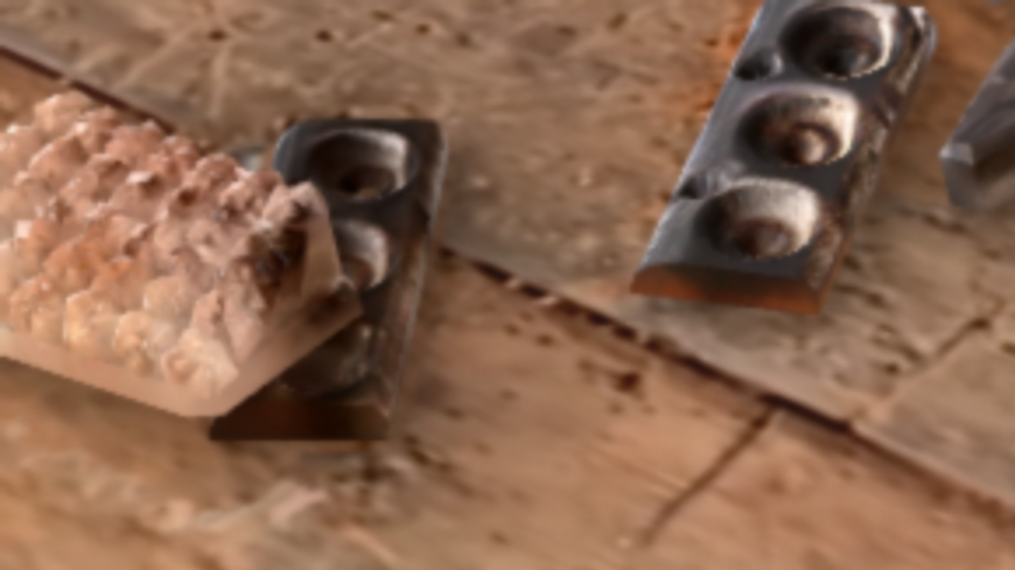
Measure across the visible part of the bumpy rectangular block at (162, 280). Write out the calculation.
Real size ≈ 4.7 cm
Edge pixels: (124, 395), (206, 151)
Size in pixels = √((206 - 124)² + (395 - 151)²) = 257 px
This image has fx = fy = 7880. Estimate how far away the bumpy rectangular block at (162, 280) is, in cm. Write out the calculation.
Depth = focal length × real size / size in pixels = 7880 × 4.7 / 257 = 144.1 cm
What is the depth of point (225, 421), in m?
1.380
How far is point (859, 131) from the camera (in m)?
1.434
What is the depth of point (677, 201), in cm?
142.1
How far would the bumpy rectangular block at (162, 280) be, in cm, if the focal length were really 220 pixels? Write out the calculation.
Depth = focal length × real size / size in pixels = 220 × 4.7 / 257 = 4.0 cm
